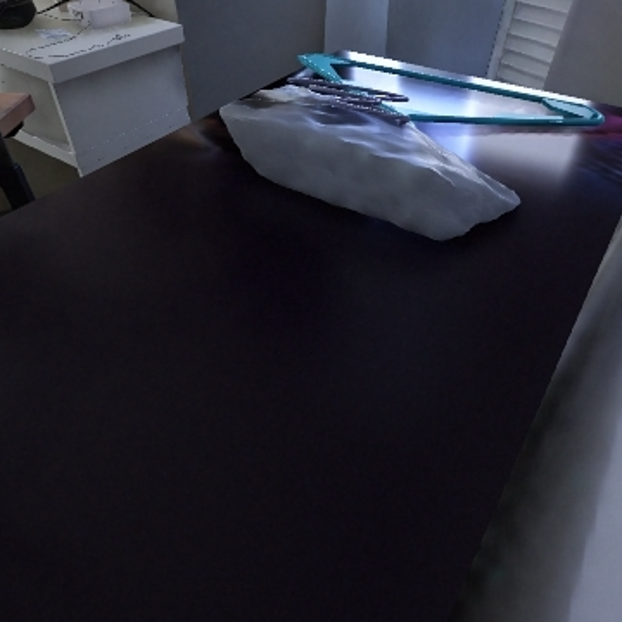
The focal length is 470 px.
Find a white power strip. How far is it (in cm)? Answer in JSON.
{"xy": [92, 11], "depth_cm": 103.9}
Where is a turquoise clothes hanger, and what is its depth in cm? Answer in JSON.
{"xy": [503, 118], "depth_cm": 51.1}
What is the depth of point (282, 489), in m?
0.233
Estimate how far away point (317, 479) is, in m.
0.236
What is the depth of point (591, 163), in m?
0.458
